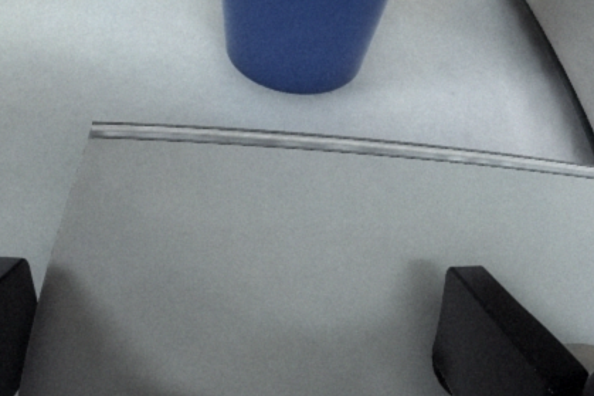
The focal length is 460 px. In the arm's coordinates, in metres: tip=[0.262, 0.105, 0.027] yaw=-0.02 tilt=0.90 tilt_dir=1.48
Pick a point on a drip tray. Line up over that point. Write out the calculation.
Drip tray: at (177, 134)
Where the gripper would land: (236, 290)
Error right in the image ≈ -0.016 m
Error up in the image ≈ 0.035 m
Image right, in the arm's axes = (cos(yaw), sin(yaw)) = (cos(-0.02), sin(-0.02)) = (1.000, -0.020)
Image up, in the arm's axes = (-sin(yaw), cos(yaw)) = (0.020, 1.000)
Move = error right * image right + error up * image up = -0.016 * (1.000, -0.020) + 0.035 * (0.020, 1.000) = (-0.015, 0.035) m
Goal = tip + move = (0.262, 0.105) + (-0.015, 0.035) = (0.247, 0.140) m
Distance to move = sqrt((-0.015)^2 + 0.035^2) = 0.038 m
Lined up to begin with (within 0.02 m)? 0.038 >= 0.02, so no
